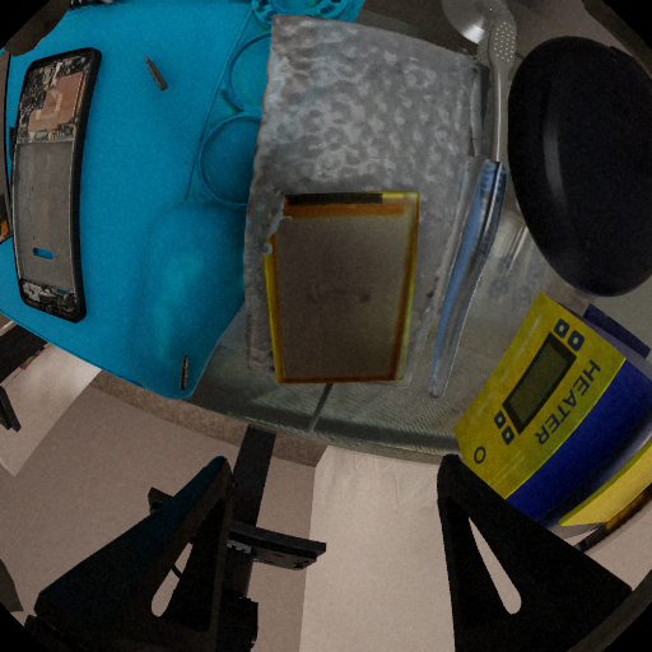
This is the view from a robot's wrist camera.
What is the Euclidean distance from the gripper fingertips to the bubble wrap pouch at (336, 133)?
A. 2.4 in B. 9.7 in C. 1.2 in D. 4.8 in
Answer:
D
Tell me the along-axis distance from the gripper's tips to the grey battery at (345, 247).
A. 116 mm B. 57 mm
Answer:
B
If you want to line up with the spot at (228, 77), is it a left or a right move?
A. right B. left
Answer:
B
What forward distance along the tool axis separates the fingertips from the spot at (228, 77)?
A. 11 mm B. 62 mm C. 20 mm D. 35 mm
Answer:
B
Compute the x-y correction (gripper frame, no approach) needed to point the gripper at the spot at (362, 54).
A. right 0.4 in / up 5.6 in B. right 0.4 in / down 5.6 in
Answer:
A
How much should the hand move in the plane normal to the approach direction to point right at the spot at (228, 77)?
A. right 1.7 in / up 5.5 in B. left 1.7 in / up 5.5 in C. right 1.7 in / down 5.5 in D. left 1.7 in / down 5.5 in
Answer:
B
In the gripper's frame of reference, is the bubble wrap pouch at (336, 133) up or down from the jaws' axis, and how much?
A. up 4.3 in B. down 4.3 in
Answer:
A
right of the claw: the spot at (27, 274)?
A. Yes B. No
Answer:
B
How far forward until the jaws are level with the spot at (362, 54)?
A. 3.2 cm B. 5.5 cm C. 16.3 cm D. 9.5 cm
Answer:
B
